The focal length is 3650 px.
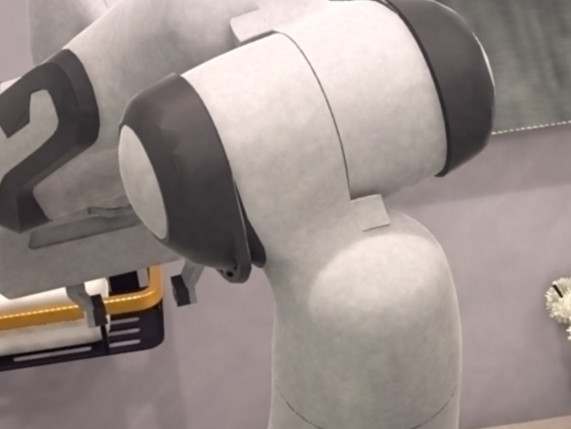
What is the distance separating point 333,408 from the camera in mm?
2068

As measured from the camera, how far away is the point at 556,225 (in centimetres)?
300.7

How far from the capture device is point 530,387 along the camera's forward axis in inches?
121.08

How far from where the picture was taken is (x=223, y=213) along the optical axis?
2.011 m

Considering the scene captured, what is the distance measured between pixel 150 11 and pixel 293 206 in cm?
17.5

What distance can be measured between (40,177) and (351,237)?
1.158 feet

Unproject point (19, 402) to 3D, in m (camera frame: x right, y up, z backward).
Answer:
(-0.222, -0.157, -3.055)

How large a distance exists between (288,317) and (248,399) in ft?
3.334

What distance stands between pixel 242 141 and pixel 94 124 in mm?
242

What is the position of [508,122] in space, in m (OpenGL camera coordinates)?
(0.180, 0.074, -2.941)

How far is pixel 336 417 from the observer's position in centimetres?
207.3

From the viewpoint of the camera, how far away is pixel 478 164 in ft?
9.771

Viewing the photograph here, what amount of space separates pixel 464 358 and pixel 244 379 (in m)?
0.185

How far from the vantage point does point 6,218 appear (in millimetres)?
2399

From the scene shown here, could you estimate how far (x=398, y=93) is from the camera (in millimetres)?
2030

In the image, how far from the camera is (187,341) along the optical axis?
303.8cm

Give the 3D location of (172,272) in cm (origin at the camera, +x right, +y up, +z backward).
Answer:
(-9.3, -4.8, -300.8)
